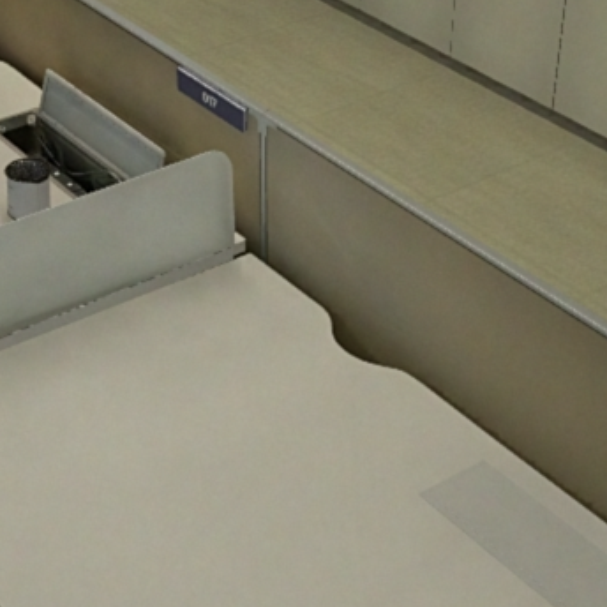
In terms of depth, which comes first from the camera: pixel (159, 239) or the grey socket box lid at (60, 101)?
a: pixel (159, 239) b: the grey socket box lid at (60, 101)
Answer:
a
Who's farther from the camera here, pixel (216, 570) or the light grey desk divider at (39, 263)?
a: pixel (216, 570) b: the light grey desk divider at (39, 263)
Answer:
b
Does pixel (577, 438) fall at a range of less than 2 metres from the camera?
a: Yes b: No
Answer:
b
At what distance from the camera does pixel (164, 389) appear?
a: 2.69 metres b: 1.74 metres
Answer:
a
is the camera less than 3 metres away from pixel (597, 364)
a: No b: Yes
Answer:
b
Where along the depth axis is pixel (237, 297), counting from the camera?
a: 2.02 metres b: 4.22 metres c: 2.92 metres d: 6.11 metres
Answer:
c
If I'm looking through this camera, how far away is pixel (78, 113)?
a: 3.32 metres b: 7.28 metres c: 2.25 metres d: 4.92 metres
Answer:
a
